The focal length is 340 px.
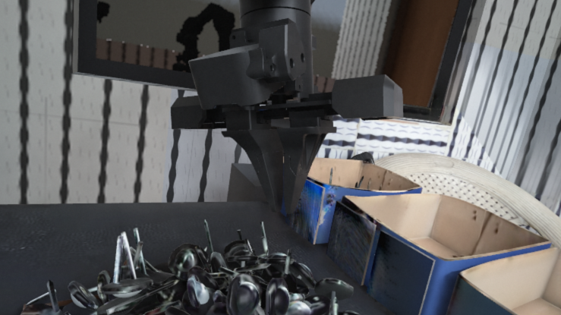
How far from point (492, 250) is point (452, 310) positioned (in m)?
0.18

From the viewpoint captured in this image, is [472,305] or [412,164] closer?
[472,305]

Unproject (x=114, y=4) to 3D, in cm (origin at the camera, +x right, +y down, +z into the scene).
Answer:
(-39.9, -36.6, 81.4)

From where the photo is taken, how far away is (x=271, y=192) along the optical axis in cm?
27.6

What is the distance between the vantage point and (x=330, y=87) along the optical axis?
3.401ft

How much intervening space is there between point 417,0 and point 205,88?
1.05 metres

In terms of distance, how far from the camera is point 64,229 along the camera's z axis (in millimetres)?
348

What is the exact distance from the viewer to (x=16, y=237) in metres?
0.32

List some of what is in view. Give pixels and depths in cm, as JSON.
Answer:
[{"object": "roofing nail", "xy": [245, 257], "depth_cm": 25.4}, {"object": "cardboard box", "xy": [411, 244], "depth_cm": 28.4}]

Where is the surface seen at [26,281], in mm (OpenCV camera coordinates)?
(-199, 97, 266)

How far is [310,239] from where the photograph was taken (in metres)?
0.40

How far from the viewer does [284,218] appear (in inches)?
18.32

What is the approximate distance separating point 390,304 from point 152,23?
0.83 meters

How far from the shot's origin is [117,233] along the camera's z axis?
357 mm

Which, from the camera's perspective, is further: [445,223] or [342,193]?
[445,223]

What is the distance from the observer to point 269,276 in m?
0.24

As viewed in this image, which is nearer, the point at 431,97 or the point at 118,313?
the point at 118,313

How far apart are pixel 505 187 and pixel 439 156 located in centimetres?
20.0
